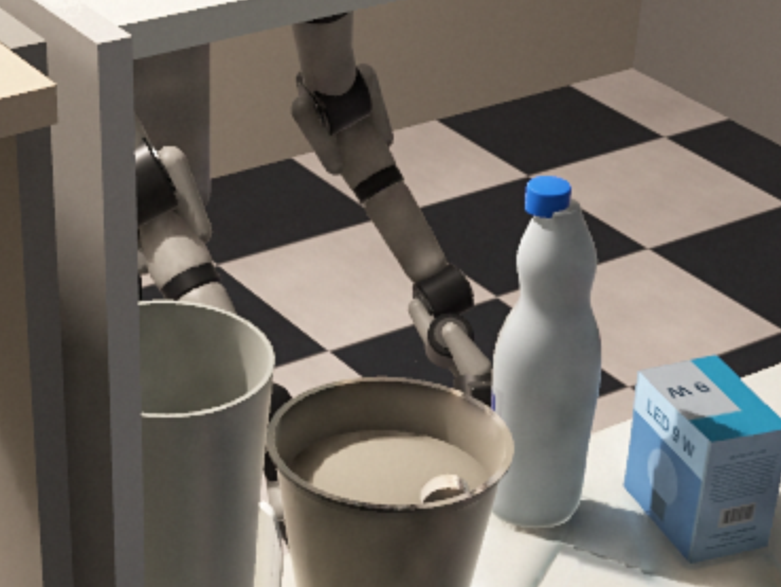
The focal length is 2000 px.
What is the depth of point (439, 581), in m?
1.326
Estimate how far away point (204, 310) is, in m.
1.182
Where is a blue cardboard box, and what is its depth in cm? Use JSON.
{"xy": [705, 463], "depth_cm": 143.1}
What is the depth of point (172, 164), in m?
2.140
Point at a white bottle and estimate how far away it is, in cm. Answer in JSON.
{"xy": [551, 272], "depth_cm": 138.8}
